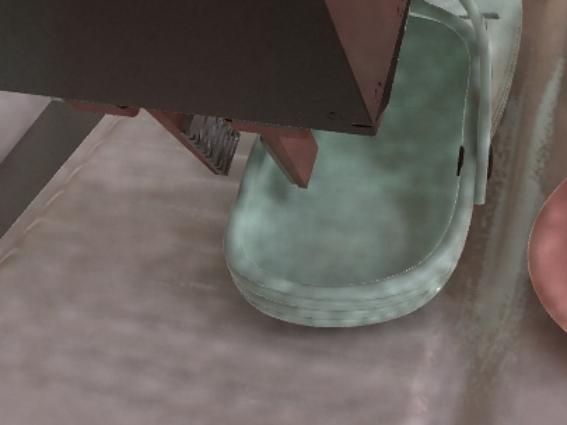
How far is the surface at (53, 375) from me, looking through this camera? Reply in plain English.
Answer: The camera sees the surface at (53, 375) at a depth of 27.7 cm.
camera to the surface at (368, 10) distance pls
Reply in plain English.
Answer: The z-distance from the camera to the surface at (368, 10) is 17.0 cm.
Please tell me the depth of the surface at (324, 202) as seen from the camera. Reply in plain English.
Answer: Along the camera's viewing axis, the surface at (324, 202) is 30.0 cm out.
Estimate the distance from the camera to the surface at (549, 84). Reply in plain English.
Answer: Looking through the camera, the surface at (549, 84) is about 34.4 cm away.
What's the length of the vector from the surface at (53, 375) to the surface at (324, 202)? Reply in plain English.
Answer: The segment joining the surface at (53, 375) and the surface at (324, 202) has a length of 12.8 cm.
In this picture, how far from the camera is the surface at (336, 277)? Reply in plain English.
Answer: In camera coordinates, the surface at (336, 277) has a depth of 26.9 cm.
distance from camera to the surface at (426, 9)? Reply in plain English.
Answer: Relative to the camera, the surface at (426, 9) sits at a depth of 29.1 cm.
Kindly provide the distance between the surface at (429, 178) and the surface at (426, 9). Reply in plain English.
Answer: The straight-line distance between the surface at (429, 178) and the surface at (426, 9) is 6.9 cm.
